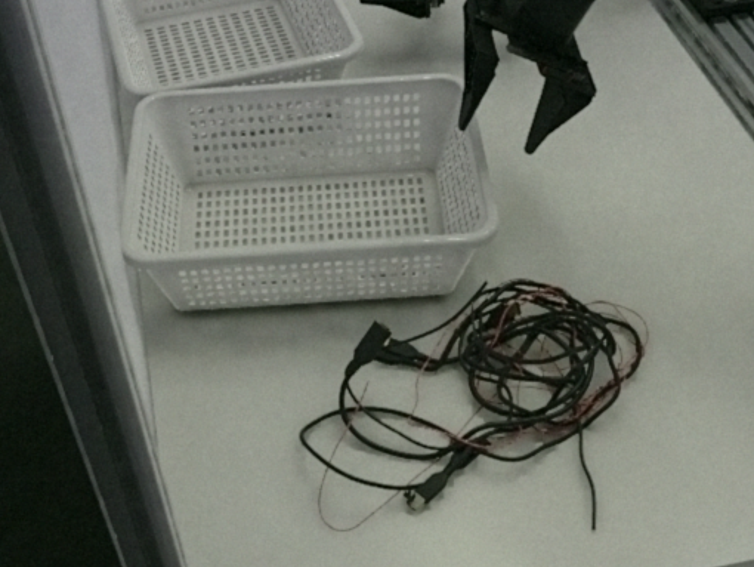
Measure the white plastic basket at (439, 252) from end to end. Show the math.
Physical span ~ 35.6 cm
Opposite edges: (122, 204), (490, 180)
Span in pixels = sqrt((490 - 122)**2 + (204 - 180)**2) = 369 px
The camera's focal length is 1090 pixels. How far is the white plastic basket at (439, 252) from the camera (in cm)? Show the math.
Distance = focal length * physical span / span in pixels = 1090 * 35.6 / 369 = 105.2 cm
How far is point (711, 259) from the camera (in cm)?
111.7
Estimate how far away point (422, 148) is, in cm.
120.9
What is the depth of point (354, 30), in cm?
123.1
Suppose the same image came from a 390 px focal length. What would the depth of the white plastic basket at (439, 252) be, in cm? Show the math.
Distance = focal length * physical span / span in pixels = 390 * 35.6 / 369 = 37.6 cm
